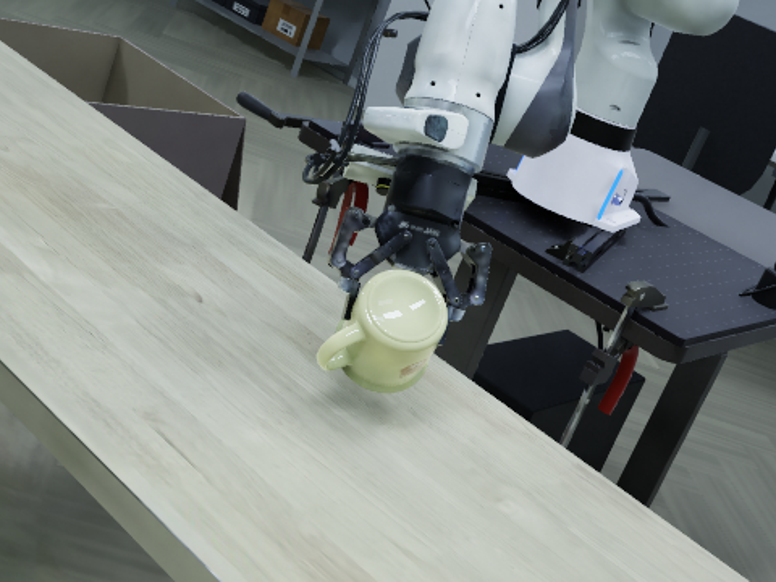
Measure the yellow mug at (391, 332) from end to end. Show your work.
True size: about 12.0 cm
Edges: (356, 382), (428, 281)
Size in the image = sqrt((428 - 356)^2 + (382 - 281)^2) = 124 px
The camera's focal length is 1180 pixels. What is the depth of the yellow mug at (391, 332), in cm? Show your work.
Depth = focal length * true size / size in the image = 1180 * 12.0 / 124 = 114.2 cm
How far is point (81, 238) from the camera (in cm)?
125.5
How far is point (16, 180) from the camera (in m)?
1.337
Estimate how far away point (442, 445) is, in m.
1.126
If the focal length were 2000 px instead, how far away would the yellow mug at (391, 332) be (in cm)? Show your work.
Depth = focal length * true size / size in the image = 2000 * 12.0 / 124 = 193.5 cm
